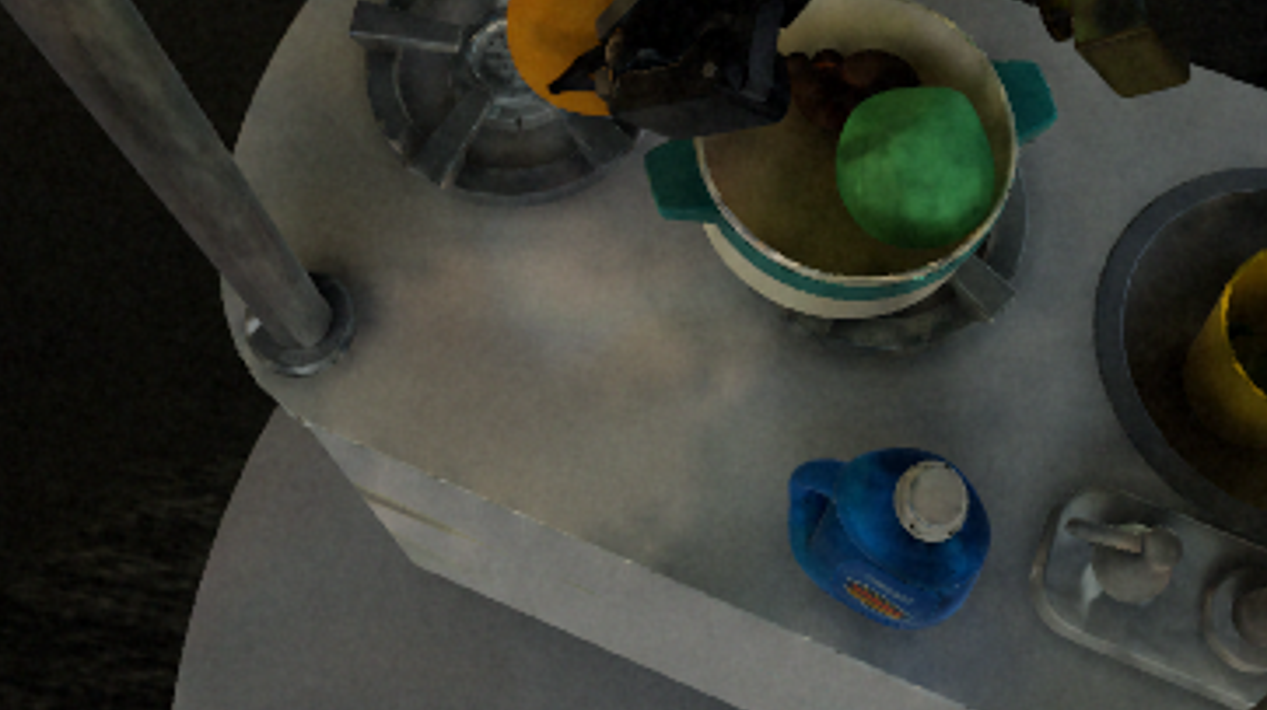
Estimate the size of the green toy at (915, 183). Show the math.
Real size ~ 6.2 cm
Edges: (915, 87), (915, 247)
Size in pixels = 247 - 87 = 160 px
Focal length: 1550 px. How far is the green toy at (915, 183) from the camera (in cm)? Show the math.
Depth = focal length * real size / size in pixels = 1550 * 6.2 / 160 = 60.1 cm
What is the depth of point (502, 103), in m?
0.674
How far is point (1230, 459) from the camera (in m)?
0.684
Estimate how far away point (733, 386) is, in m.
0.635
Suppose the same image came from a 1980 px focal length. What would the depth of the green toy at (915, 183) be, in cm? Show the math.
Depth = focal length * real size / size in pixels = 1980 * 6.2 / 160 = 76.7 cm
